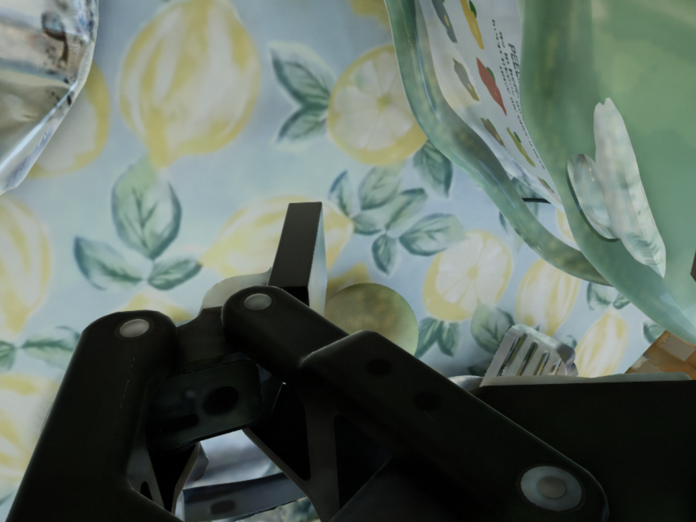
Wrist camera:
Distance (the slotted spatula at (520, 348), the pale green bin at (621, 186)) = 0.31 meters
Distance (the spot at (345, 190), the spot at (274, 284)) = 0.32 meters
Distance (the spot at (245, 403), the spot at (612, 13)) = 0.16 meters
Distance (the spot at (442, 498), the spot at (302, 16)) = 0.34 meters
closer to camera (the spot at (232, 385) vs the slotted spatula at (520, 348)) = The spot at (232, 385)
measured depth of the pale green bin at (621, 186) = 0.24 meters
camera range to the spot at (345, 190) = 0.44 meters
